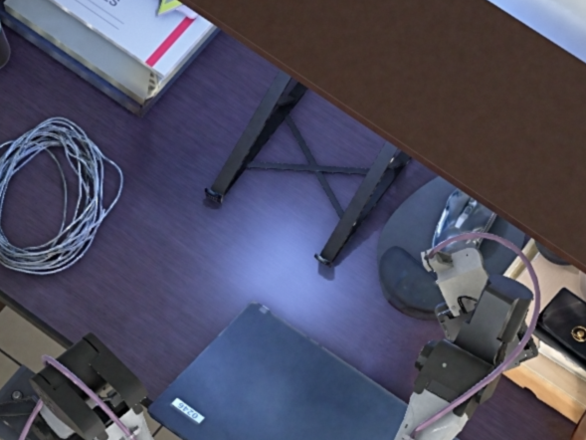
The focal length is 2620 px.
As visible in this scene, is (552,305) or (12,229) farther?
(12,229)

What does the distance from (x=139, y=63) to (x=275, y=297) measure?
0.392m

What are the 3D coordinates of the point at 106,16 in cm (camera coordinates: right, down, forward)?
(-26.2, -28.6, 369.3)

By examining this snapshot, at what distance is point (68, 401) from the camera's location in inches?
120.48

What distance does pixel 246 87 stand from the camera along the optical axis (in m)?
3.703

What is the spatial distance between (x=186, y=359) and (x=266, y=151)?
0.328 meters

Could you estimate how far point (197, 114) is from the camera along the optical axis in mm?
3688

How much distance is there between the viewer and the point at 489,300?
2.968m

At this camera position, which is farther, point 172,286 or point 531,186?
point 172,286

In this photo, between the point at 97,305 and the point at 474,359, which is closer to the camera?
the point at 474,359

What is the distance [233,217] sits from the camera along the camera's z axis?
361.5 cm

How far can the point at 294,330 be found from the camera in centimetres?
351.5

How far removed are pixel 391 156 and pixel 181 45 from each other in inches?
13.72

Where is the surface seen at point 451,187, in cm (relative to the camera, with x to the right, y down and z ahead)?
(21.8, -4.5, 361.4)

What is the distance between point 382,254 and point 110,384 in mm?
629

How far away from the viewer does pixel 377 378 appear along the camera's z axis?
3500 mm

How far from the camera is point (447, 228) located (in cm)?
355.0
